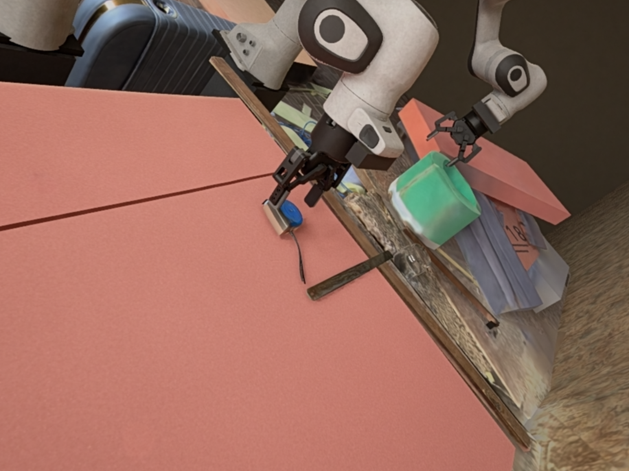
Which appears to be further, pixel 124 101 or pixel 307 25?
pixel 124 101

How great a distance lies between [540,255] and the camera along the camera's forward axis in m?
1.831

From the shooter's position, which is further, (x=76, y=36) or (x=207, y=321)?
(x=76, y=36)

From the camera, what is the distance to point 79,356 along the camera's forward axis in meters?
0.418

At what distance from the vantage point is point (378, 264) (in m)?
0.896

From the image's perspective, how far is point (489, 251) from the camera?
152.0cm

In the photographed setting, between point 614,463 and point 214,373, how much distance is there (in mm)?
810

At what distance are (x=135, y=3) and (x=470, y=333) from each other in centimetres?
152.2

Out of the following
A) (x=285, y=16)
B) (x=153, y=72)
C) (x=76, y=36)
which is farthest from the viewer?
(x=153, y=72)

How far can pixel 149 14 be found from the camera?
1.586m

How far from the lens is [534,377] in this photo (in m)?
1.388

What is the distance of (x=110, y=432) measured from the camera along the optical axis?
0.397 meters

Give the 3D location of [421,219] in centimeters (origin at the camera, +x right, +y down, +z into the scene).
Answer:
(30.1, -4.4, 129.3)

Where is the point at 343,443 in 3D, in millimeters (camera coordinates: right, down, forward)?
(36, 256, 569)

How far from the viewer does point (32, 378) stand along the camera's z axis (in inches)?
15.04

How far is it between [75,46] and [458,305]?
108.2 cm

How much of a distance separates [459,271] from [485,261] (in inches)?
5.43
